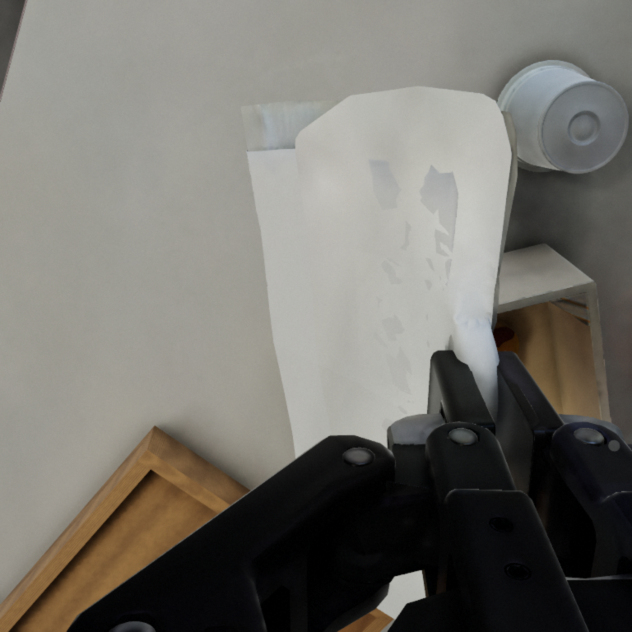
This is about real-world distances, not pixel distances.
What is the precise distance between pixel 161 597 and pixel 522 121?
0.280 meters

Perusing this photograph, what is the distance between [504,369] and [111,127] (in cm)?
24.9

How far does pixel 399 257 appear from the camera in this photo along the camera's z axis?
188mm

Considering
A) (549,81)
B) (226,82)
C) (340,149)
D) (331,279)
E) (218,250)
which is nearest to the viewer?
(340,149)

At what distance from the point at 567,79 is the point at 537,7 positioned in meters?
0.048

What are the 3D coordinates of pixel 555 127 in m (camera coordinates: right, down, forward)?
(0.097, -0.077, 0.303)

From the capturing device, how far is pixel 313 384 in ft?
0.798

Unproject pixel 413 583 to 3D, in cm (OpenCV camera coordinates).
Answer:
(3.0, 8.2, 22.9)

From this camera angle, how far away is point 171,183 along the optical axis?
35.3 cm

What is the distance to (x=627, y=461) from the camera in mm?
117

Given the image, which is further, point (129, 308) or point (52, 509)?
point (52, 509)

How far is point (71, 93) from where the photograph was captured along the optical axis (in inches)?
13.24

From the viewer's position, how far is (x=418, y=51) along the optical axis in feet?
1.108

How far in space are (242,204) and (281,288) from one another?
124 mm

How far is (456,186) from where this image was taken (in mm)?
166

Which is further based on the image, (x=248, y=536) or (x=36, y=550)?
(x=36, y=550)

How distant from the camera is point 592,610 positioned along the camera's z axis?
0.091 meters
